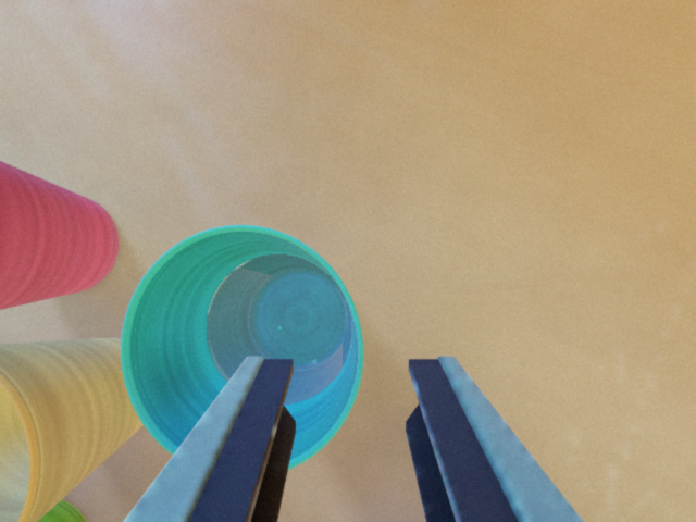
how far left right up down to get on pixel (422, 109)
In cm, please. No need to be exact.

right by 4 cm, then up by 9 cm

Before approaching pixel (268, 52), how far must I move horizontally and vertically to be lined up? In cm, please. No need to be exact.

left by 5 cm, then up by 12 cm

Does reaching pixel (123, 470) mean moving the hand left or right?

left

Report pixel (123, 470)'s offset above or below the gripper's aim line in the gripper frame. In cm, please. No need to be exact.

down by 10 cm

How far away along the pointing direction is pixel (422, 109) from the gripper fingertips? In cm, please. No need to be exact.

12 cm

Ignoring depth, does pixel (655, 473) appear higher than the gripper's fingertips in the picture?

no

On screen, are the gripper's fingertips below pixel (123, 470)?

no

